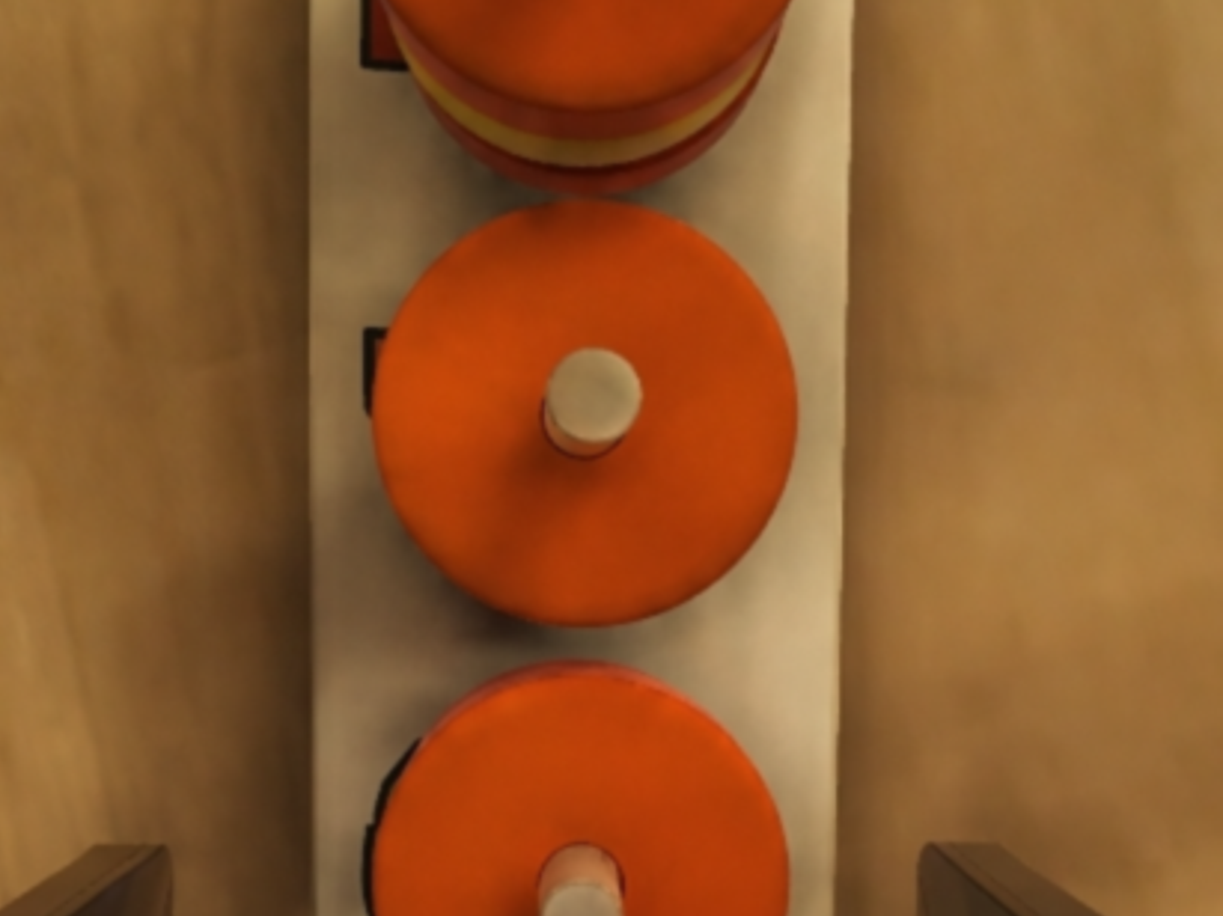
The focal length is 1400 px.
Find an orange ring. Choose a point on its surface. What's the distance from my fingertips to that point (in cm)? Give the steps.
Where the fingertips would meet: pixel (552, 907), depth ≈ 15.1 cm
Orange ring: pixel (456, 414), depth ≈ 11.9 cm
Ahead = object depth − fingertip depth = 11.9 − 15.1 = -3.2 cm
Right of the fingertips ≈ -0.8 cm
Down from the fingertips ≈ -4.9 cm
Distance = √(ahead² + right² + down²) = √((-3.2)² + (-0.8)² + (-4.9)²) = 5.9 cm
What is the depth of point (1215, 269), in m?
0.151
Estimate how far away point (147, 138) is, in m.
0.150
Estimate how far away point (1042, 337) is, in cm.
15.1
